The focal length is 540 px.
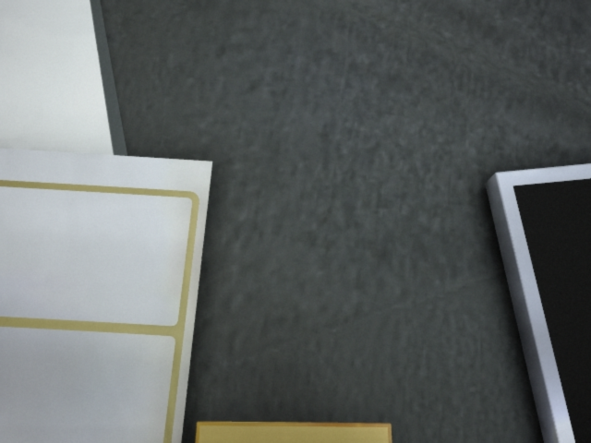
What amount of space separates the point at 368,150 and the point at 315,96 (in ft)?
0.104

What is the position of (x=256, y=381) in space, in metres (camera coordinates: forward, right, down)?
(0.187, -0.013, 0.055)

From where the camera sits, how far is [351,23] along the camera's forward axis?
22.7 cm

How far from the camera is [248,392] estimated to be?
18.6 cm

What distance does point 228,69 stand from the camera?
0.225m

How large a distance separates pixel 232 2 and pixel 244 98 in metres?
0.046

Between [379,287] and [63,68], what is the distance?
0.153m

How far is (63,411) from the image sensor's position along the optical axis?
0.178 meters

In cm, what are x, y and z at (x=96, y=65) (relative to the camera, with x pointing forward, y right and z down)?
(22.1, -8.1, -6.3)

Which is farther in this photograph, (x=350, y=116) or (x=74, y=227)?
(x=350, y=116)

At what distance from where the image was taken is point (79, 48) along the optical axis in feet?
0.731

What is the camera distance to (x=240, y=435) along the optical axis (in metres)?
0.142

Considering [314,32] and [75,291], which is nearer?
[75,291]

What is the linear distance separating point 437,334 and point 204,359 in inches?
3.25

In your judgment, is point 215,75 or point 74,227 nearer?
point 74,227

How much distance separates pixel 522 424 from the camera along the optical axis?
0.185 metres

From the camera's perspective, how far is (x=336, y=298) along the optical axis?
0.648ft

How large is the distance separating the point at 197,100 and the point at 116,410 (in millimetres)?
120

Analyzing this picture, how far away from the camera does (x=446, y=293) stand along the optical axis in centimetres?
19.9

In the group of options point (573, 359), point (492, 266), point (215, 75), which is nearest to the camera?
point (573, 359)

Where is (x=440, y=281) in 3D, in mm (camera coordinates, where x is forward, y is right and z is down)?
(201, 53, 22)

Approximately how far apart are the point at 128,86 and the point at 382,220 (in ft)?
0.378

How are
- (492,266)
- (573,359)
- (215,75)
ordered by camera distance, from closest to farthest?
1. (573,359)
2. (492,266)
3. (215,75)
